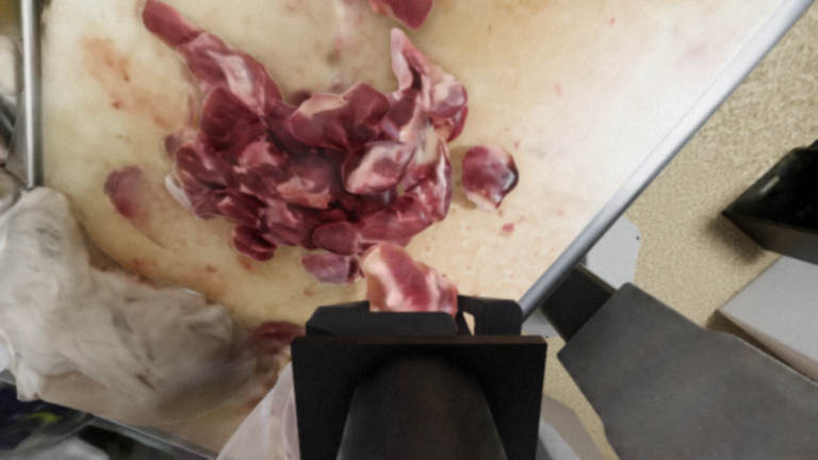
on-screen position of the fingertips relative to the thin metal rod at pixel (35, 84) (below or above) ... below
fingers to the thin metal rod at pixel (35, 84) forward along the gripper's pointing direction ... 1.5 inches
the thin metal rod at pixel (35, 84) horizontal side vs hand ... left
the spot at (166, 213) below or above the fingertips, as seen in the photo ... above
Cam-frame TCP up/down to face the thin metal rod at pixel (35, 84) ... up
